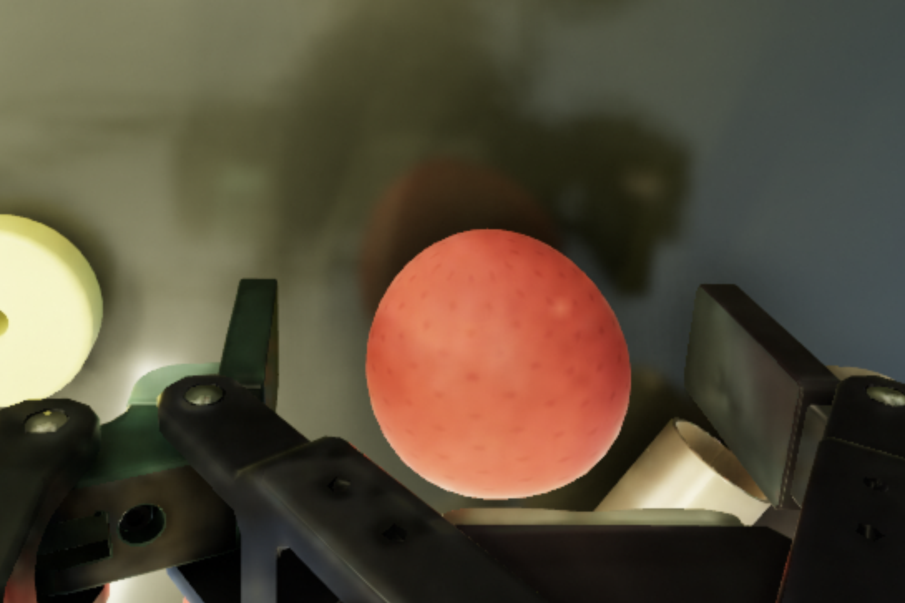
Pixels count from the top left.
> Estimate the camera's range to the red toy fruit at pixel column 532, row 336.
Its depth is about 14.1 centimetres.
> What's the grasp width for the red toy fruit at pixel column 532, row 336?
Looks like 4.4 centimetres.
